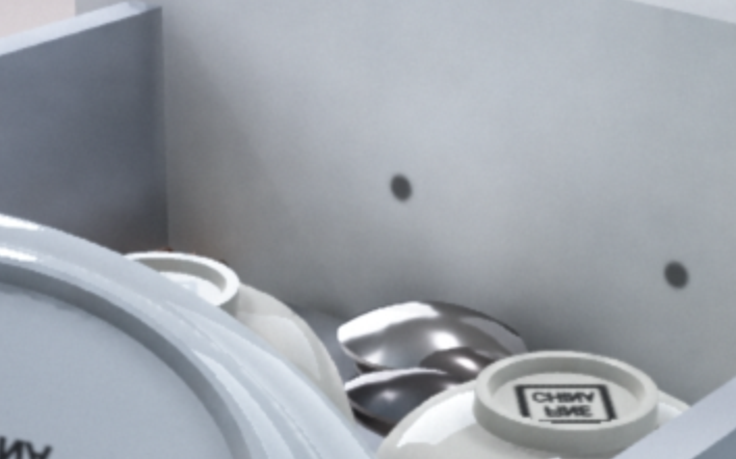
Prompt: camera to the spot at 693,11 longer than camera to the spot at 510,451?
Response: Yes.

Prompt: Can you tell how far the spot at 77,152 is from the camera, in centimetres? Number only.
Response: 72.9

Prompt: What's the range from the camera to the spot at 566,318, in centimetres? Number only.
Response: 67.8

